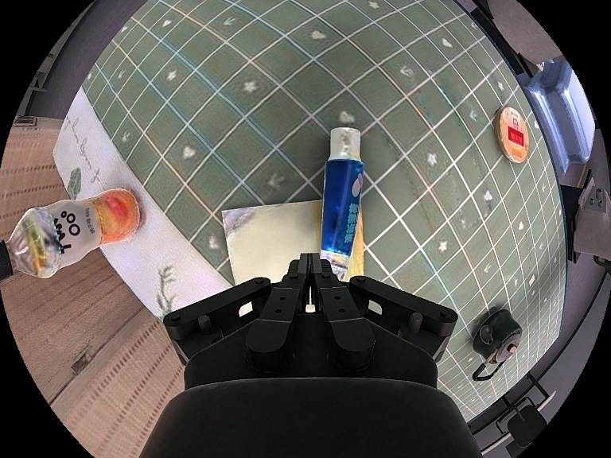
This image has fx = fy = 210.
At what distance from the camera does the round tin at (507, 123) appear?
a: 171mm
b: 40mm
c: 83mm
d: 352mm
a
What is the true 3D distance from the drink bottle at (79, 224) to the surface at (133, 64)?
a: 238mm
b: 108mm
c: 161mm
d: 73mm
a
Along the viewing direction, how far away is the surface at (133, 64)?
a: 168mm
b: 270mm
a
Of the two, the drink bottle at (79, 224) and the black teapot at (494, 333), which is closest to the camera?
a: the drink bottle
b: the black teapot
a
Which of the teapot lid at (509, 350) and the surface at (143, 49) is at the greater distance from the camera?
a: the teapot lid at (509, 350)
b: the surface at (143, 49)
a
